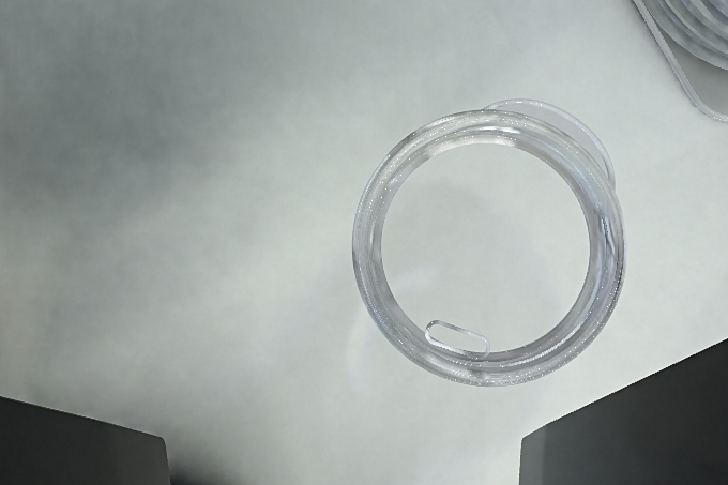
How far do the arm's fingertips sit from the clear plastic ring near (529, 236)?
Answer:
Around 11 cm to the clear plastic ring near (529, 236).
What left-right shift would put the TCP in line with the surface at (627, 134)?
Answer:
Something like 8 cm right.
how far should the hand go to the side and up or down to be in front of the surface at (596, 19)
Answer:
7 cm right and 7 cm up should do it.
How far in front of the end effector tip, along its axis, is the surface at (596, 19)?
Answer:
13 cm forward.
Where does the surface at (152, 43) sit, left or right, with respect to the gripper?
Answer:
Left, judging by the image.
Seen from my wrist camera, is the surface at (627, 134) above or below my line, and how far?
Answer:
Shift 3 cm up to line up.
